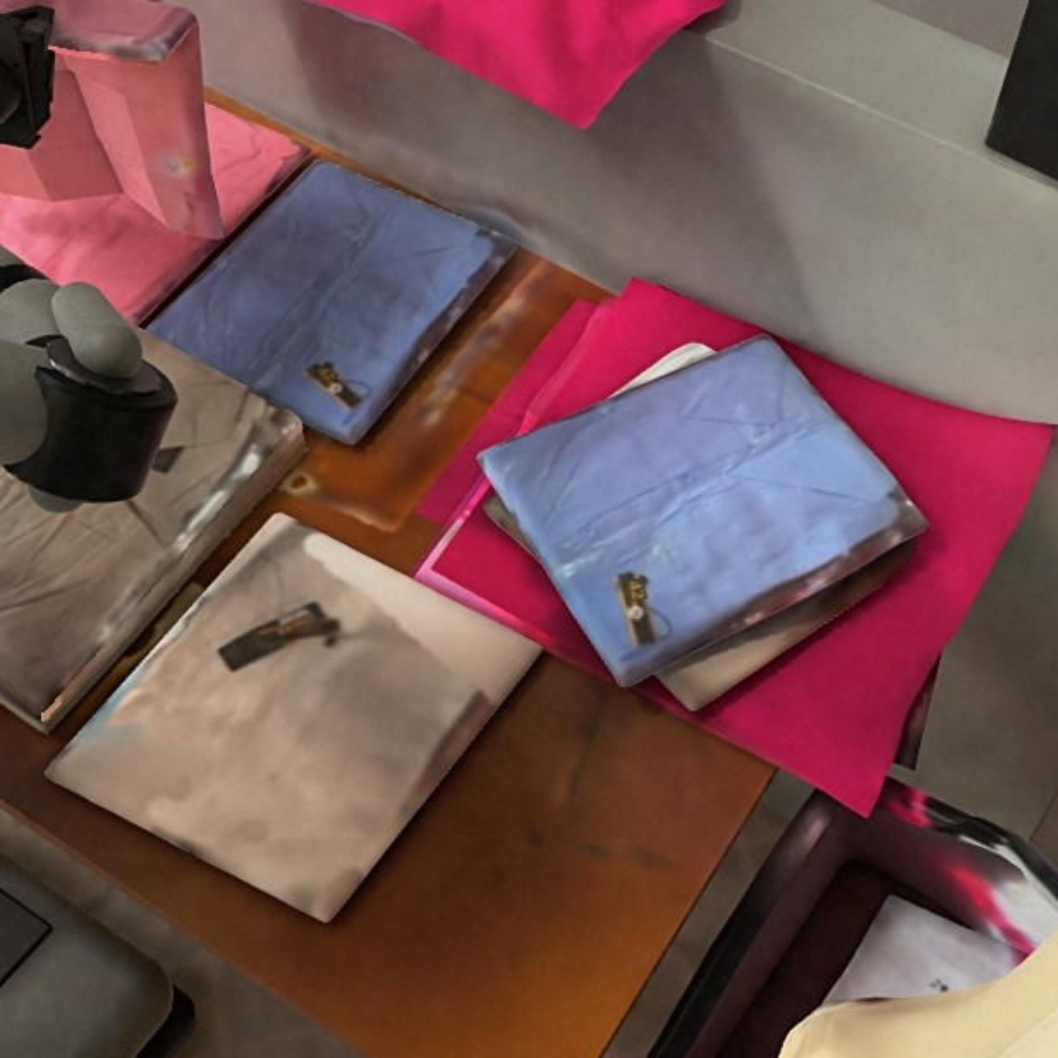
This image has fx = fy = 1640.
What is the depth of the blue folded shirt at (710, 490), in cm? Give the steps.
Physical size ≈ 28.7 cm
Edge pixels: (548, 572), (844, 424)
Size in the image = √((844 − 548)² + (572 − 424)²) = 331 px
Distance from the camera = focal length × physical size / size in the image = 1640 × 28.7 / 331 = 142.2 cm
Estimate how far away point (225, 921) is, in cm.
113.5
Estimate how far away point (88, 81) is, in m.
1.35
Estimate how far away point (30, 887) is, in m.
1.72
